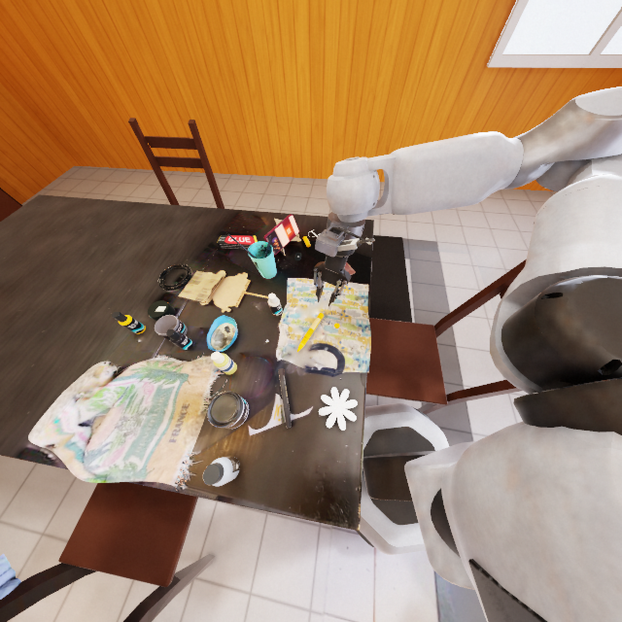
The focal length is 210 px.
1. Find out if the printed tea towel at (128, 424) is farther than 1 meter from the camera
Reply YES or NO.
NO
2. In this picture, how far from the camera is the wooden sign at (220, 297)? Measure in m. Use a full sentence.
The wooden sign at (220, 297) lies at roughly 0.703 meters from the camera.
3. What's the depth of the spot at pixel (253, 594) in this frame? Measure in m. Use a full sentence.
From the viewpoint of this photo, the spot at pixel (253, 594) is 0.907 meters away.
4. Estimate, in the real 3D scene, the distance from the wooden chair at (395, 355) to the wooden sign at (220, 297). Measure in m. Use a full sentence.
The Euclidean distance from the wooden chair at (395, 355) to the wooden sign at (220, 297) measures 0.768 meters.
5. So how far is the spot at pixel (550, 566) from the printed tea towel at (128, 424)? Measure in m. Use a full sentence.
The distance from the spot at pixel (550, 566) to the printed tea towel at (128, 424) is 0.715 meters.
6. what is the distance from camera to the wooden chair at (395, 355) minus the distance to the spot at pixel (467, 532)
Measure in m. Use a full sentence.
The wooden chair at (395, 355) is farther from the camera than the spot at pixel (467, 532) by 0.734 meters.
